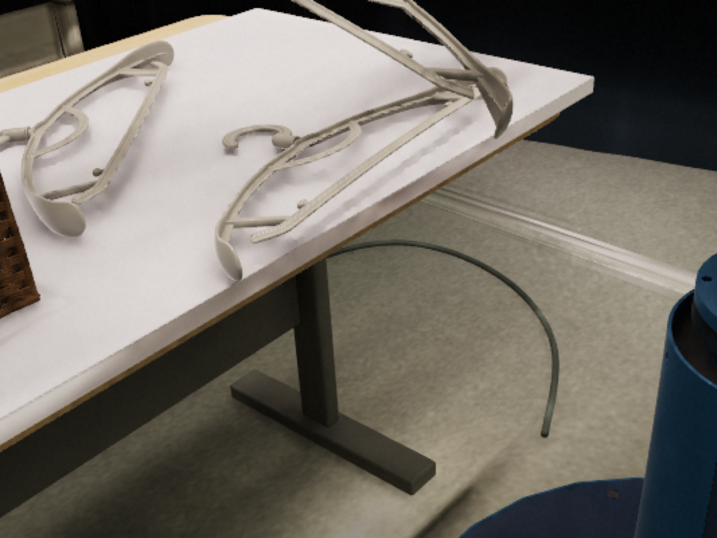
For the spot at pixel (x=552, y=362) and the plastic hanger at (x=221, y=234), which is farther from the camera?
The spot at pixel (x=552, y=362)
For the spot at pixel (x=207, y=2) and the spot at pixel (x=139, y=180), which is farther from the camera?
The spot at pixel (x=207, y=2)
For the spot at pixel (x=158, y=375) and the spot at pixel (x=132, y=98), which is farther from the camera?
The spot at pixel (x=158, y=375)
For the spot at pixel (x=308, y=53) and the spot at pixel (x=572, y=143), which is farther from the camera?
The spot at pixel (x=572, y=143)
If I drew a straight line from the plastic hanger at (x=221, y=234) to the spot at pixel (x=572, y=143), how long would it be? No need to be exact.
72 in
